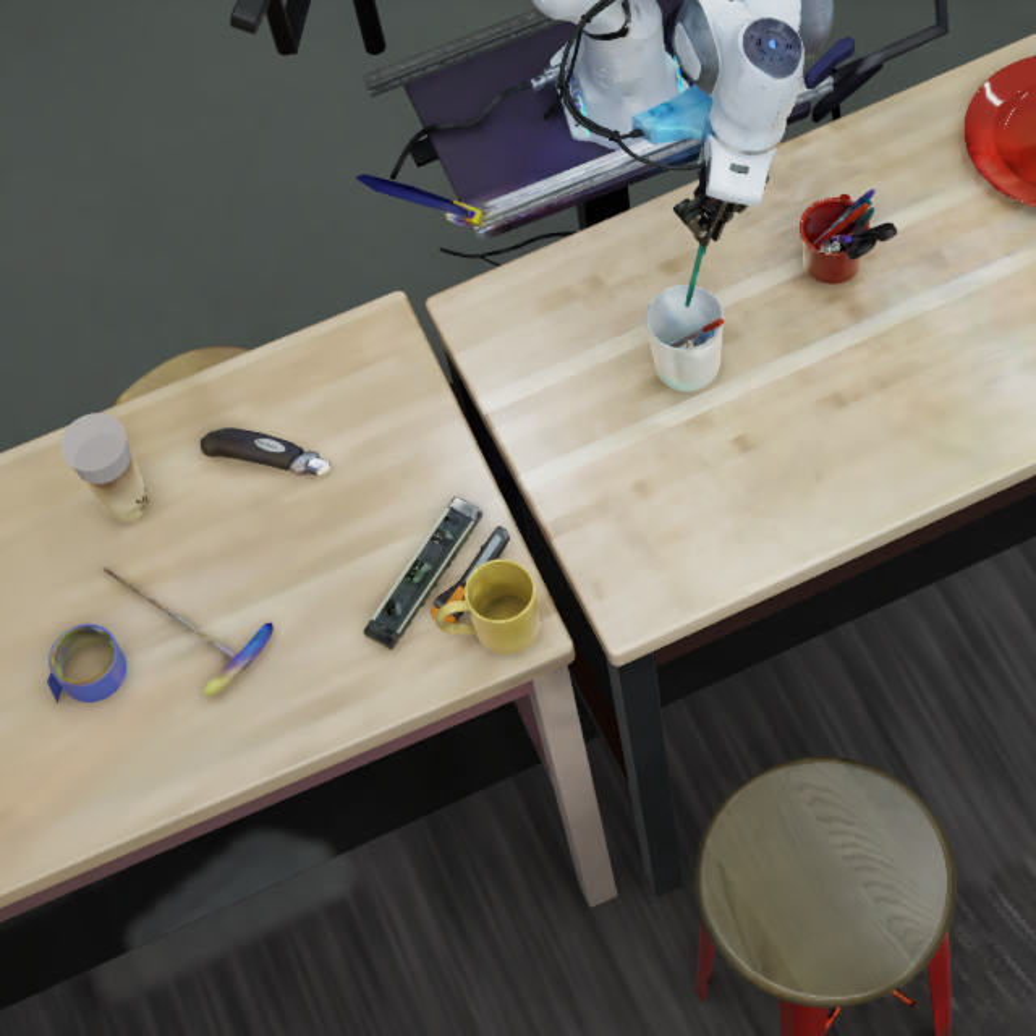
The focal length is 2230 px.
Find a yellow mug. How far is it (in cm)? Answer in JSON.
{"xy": [501, 615], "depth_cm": 277.7}
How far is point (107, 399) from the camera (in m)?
4.152
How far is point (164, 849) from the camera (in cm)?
279.6
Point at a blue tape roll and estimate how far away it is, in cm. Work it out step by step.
Pixel: (107, 682)
Opposite edges: (87, 623), (87, 702)
Apparent span = 702 - 623 = 79 px
Real span ≈ 9.8 cm
Depth = focal length · real span / apparent span = 2230 · 9.8 / 79 = 276.6 cm
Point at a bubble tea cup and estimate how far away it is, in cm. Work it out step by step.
Pixel: (89, 439)
Opposite edges: (84, 480), (132, 456)
Apparent span = √((132 - 84)² + (480 - 456)²) = 54 px
Real span ≈ 6.7 cm
Depth = focal length · real span / apparent span = 2230 · 6.7 / 54 = 276.7 cm
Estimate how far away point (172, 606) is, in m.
2.837
